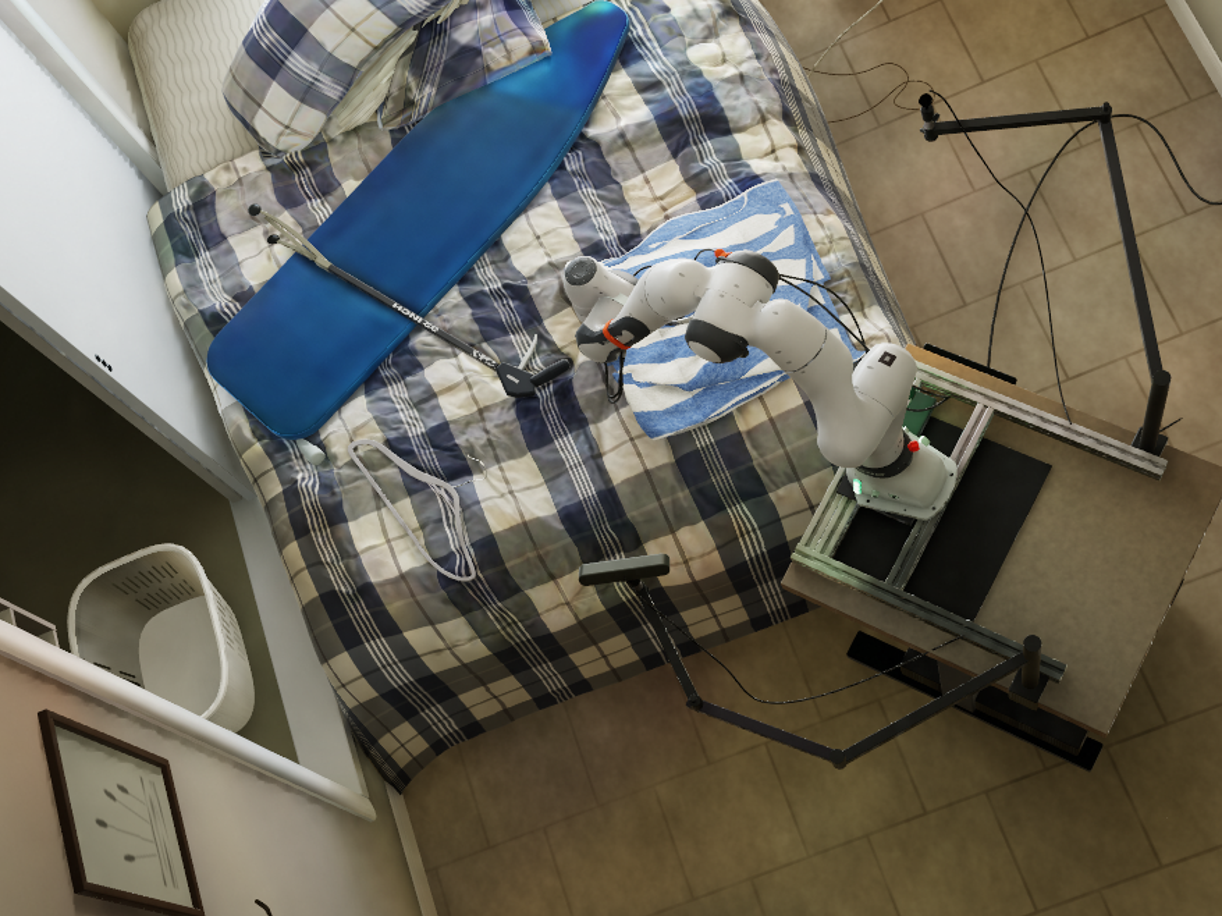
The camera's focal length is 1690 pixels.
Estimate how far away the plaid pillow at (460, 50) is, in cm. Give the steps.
Actual size ≈ 40.0 cm
Opposite edges: (388, 86), (535, 13)
Size in pixels = sqrt((535 - 388)^2 + (86 - 13)^2) = 164 px
Distance from the camera = focal length * actual size / size in pixels = 1690 * 40.0 / 164 = 412.2 cm
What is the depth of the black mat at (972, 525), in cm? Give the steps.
Actual size ≈ 15.3 cm
Opposite edges: (943, 511), (1011, 545)
Size in pixels = sqrt((1011 - 943)^2 + (545 - 511)^2) = 76 px
Distance from the camera = focal length * actual size / size in pixels = 1690 * 15.3 / 76 = 340.2 cm
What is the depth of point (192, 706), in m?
4.229
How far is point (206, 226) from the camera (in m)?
4.239
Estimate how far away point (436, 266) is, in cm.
400.6
